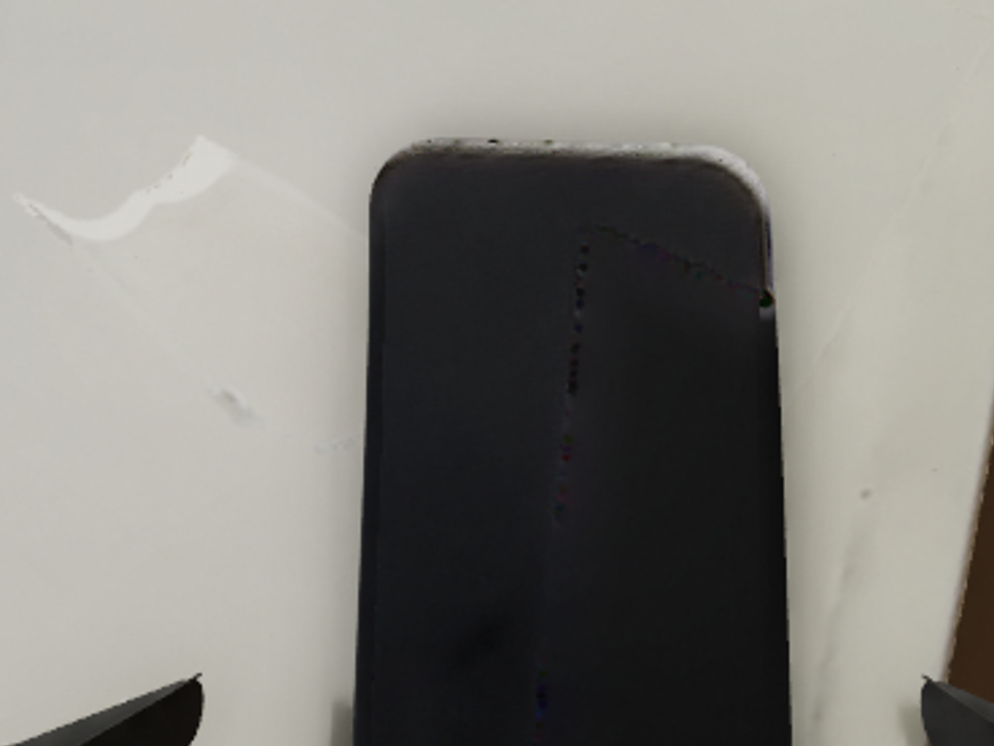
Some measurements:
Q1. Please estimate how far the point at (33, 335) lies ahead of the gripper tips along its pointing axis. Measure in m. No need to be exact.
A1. 0.04 m

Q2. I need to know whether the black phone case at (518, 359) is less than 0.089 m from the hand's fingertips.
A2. Yes

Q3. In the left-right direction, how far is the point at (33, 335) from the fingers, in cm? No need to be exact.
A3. 10 cm to the left

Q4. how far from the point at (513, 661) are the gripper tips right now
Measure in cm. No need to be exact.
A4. 2 cm

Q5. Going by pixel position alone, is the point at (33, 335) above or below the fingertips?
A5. Above

